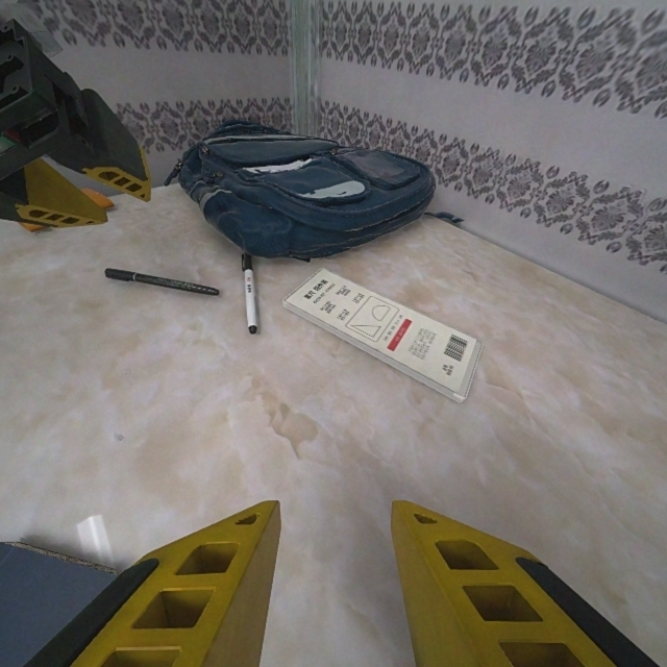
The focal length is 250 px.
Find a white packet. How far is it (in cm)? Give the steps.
Pixel: (431, 347)
Edges: (299, 285), (474, 373)
Size in the image = sqrt((474 - 299)**2 + (373 - 285)**2) = 196 px
Physical size ~ 20.3 cm
Depth = focal length * physical size / size in the image = 250 * 20.3 / 196 = 25.9 cm
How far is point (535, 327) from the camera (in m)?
0.287
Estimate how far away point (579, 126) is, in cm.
31.2
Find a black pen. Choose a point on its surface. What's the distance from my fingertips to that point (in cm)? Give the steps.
Where the fingertips would meet: pixel (335, 512), depth ~ 8.5 cm
Black pen: pixel (204, 290), depth ~ 27.7 cm
Forward = object depth - fingertip depth = 27.7 - 8.5 = 19.2 cm
Right of the fingertips ~ -14.4 cm
Down from the fingertips ~ -11.0 cm
Distance = sqrt(forward**2 + right**2 + down**2) = sqrt(19.2**2 + (-14.4)**2 + (-11.0)**2) = 26.4 cm
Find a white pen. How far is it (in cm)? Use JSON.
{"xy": [253, 326], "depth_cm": 24.8}
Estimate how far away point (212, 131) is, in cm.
51.2
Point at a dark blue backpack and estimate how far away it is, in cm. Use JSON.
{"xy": [266, 189], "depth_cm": 29.9}
